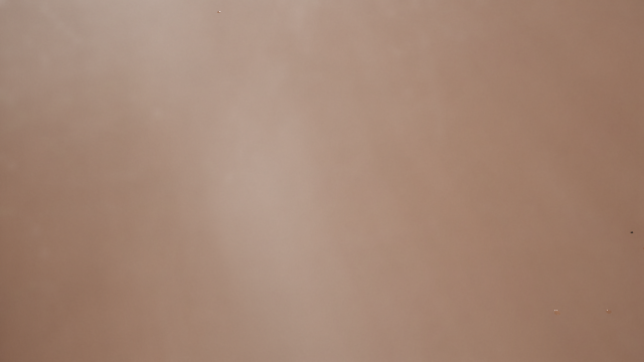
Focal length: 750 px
What's the depth to pixel column 243, row 183? A rough figure will do.
0.40 m, roughly.

What's the distance to pixel column 314, row 262 from the camera position? A rough figure will do.
0.36 m or so.

Say which is nearer to the lens: pixel column 231, row 56 or pixel column 573, row 187.
pixel column 573, row 187

Measure the straight-line distance from pixel column 243, row 183 to pixel column 307, row 275. A rough figure will do.
Looks like 0.08 m.

From where this photo was taken, how far away is pixel column 307, row 275? A rough figure will do.
Somewhere near 0.35 m.

depth from camera for pixel column 18, row 102
A rough figure will do.
About 0.46 m.

Is pixel column 576, row 250 more than 0.5 m from where the picture was taken? Return a boolean.
false

